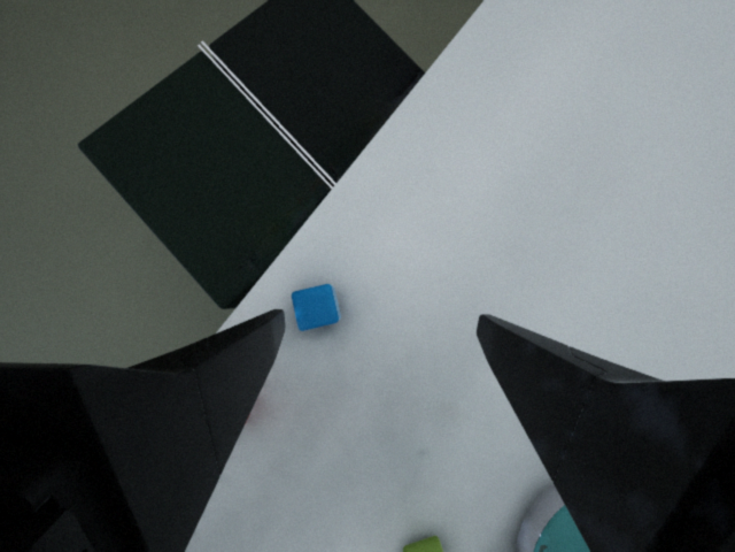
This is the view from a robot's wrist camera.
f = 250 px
The distance from the camera to the blue toy block at pixel (x=314, y=307) is 158 mm.
As for the surface at (x=156, y=321) and the surface at (x=316, y=382), the farther away is the surface at (x=156, y=321).
Judging by eye, the surface at (x=221, y=445) is 71 mm from the camera.
The depth of the surface at (x=95, y=307) is 887 mm.
The camera is separated from the surface at (x=683, y=79) by 212 mm.
The camera is separated from the surface at (x=532, y=117) by 204 mm.
